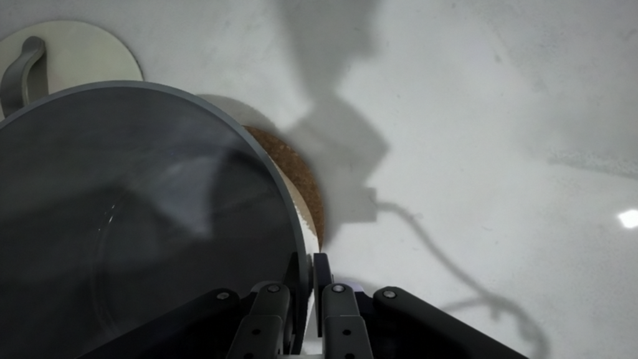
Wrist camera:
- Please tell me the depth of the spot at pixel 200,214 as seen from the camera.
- roughly 24.1 cm
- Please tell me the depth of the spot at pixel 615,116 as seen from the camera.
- roughly 27.0 cm
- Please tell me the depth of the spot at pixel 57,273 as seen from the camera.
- roughly 21.3 cm
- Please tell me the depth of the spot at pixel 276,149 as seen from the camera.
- roughly 27.2 cm
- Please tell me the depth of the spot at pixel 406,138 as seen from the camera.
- roughly 27.7 cm
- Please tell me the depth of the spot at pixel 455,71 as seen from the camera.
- roughly 28.5 cm
